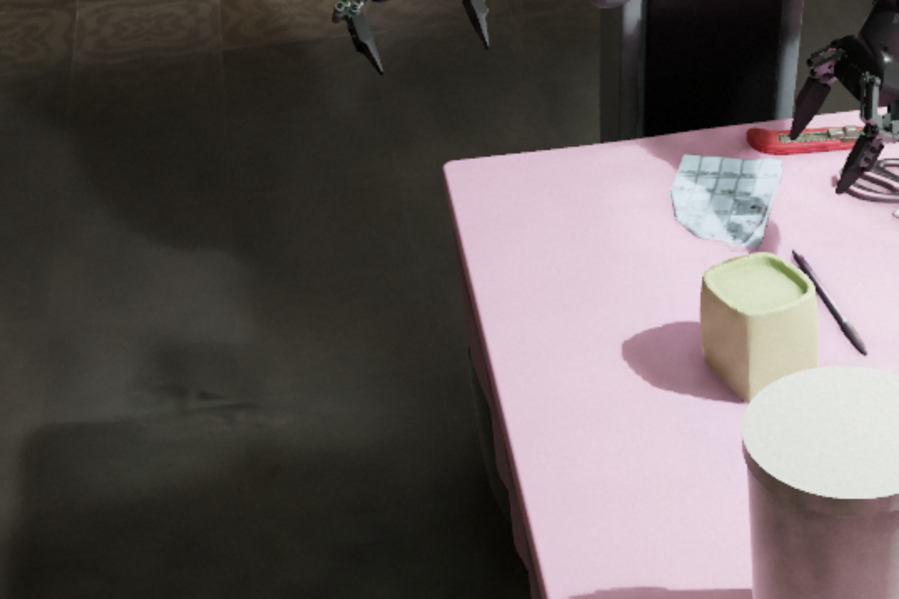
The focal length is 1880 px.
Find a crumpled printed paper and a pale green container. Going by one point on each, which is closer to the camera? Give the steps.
Crumpled printed paper: pixel (731, 206), depth: about 182.9 cm
Pale green container: pixel (754, 332), depth: about 153.0 cm
Depths: 153.0 < 182.9
Closer: pale green container
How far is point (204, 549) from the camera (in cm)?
248.8
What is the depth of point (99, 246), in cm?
312.6
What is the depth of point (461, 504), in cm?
254.5
